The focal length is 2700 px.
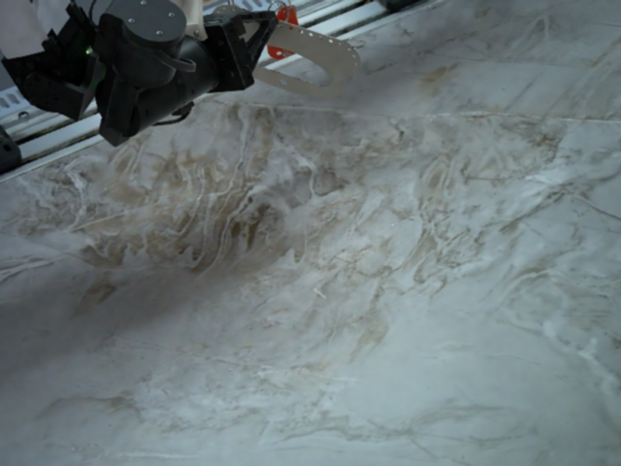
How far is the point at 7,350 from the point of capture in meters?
2.394

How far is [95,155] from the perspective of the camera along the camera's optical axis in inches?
101.99

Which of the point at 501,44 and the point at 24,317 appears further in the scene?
the point at 501,44

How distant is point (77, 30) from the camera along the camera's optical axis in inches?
94.04

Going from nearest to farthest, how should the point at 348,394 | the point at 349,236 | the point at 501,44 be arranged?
the point at 348,394
the point at 349,236
the point at 501,44

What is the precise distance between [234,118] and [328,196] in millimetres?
154

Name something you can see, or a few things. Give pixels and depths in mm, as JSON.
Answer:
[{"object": "grey key holder", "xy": [340, 61], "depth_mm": 2515}]

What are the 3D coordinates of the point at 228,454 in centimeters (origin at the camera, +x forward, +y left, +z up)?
(227.7, 6.9, -18.7)

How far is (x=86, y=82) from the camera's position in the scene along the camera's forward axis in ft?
7.779

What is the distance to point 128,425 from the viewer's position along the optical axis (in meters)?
2.312

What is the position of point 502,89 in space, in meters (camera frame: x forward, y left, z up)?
(2.621, -0.186, 0.139)

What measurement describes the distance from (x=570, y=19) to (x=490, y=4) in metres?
0.085

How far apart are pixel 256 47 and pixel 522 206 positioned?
0.285m

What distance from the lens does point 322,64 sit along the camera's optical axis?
252.6 centimetres

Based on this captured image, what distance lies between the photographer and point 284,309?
240.8 centimetres

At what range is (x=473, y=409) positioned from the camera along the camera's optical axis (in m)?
2.296

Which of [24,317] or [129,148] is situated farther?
[129,148]

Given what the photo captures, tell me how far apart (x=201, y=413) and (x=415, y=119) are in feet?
1.410
